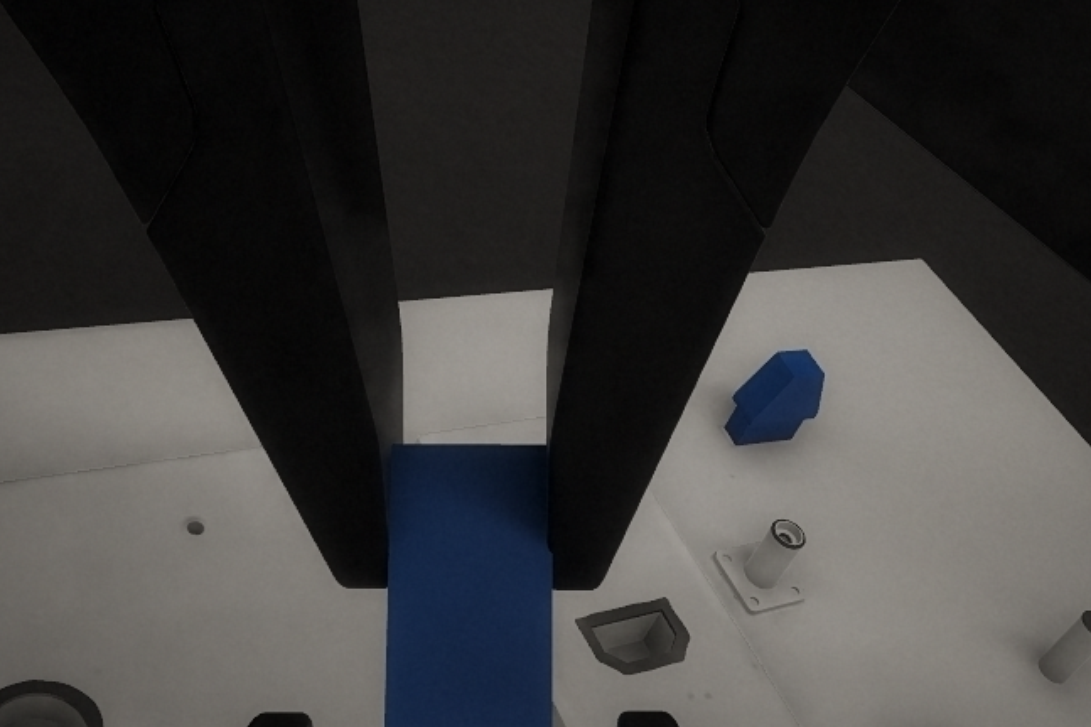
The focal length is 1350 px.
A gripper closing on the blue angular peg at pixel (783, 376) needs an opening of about 0.03 metres.
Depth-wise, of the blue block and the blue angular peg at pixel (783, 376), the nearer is the blue block.
